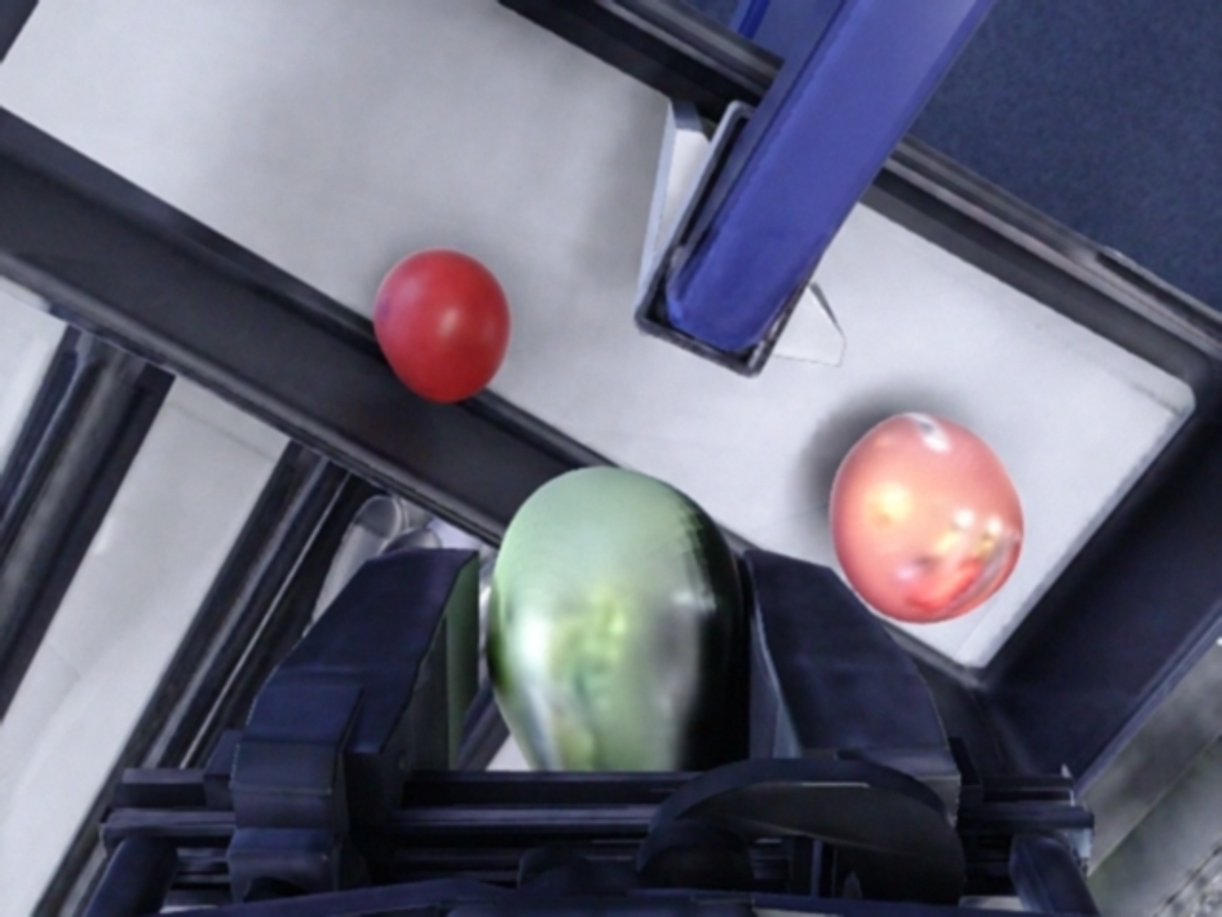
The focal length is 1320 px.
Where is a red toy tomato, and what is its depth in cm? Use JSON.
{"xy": [907, 482], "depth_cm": 27.4}
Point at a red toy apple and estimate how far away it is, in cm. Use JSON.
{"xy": [417, 310], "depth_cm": 26.6}
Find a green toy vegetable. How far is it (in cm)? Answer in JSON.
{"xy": [623, 619], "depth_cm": 15.3}
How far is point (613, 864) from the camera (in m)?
0.119
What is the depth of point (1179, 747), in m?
0.424
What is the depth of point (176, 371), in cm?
25.4
